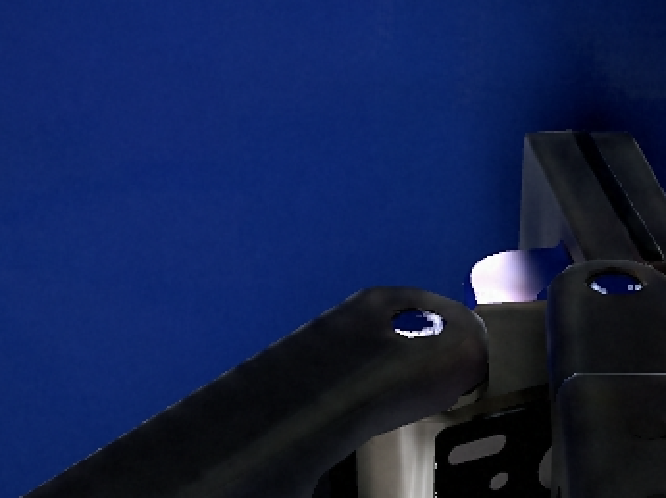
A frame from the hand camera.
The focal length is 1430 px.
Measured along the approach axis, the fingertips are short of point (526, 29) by 1.2 cm.
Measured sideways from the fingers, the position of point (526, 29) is 0.5 cm left.
